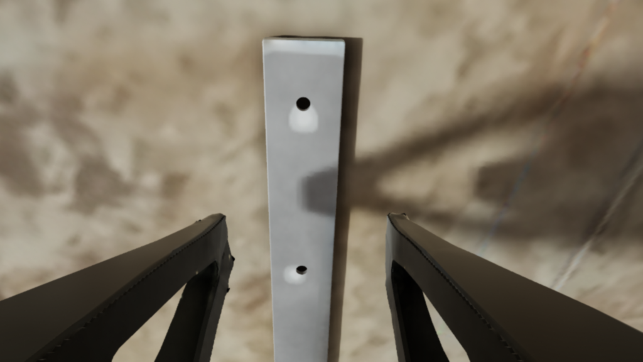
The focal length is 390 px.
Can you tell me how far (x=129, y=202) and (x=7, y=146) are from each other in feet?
0.128

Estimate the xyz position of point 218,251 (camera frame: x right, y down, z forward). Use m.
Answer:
(-0.026, 0.018, 0.098)

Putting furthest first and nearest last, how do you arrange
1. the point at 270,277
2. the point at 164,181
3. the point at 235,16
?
1. the point at 270,277
2. the point at 164,181
3. the point at 235,16

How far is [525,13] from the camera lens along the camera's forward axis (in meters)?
0.108

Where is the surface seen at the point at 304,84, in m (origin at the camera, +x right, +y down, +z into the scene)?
(-0.005, -0.027, 0.111)

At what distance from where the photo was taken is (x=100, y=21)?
10.6 centimetres

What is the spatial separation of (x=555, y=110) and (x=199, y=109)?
4.31 inches

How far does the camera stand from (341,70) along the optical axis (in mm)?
109

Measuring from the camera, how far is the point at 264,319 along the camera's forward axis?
161 millimetres

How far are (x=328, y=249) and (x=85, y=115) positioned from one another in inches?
3.49

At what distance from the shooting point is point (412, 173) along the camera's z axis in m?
0.131

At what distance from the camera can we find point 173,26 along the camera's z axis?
0.107 metres

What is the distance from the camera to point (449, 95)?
0.119 m

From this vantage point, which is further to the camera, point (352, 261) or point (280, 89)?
point (352, 261)

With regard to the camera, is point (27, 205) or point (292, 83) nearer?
point (292, 83)

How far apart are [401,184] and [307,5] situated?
0.208ft

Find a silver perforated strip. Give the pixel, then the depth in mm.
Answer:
(311, 200), 129 mm

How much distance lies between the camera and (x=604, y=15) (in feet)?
0.358
